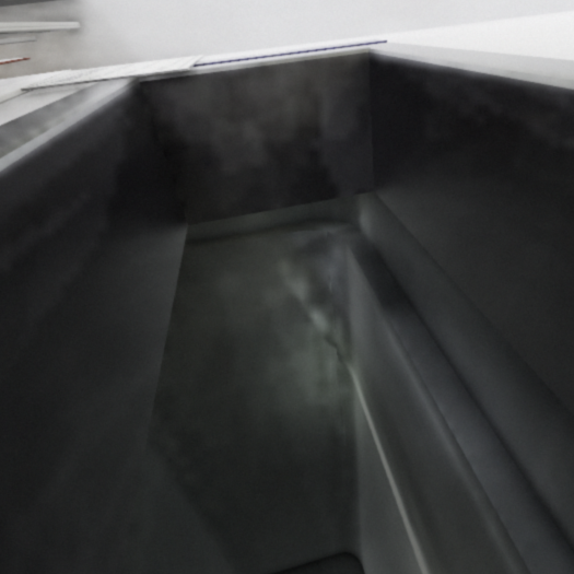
* **the point at (x=244, y=65) depth:** 21.2 cm.
* **closer one (the point at (x=190, y=515), the point at (x=121, y=37)):** The point at (x=121, y=37).
* **camera distance difference the point at (x=281, y=561) vs the point at (x=536, y=456):** 51.7 cm.
* **the point at (x=536, y=456) to the point at (x=244, y=65) dist:** 22.9 cm.
* **distance camera to the point at (x=376, y=329):** 26.9 cm.
* **the point at (x=121, y=37) / the point at (x=281, y=561) distance:** 73.0 cm.
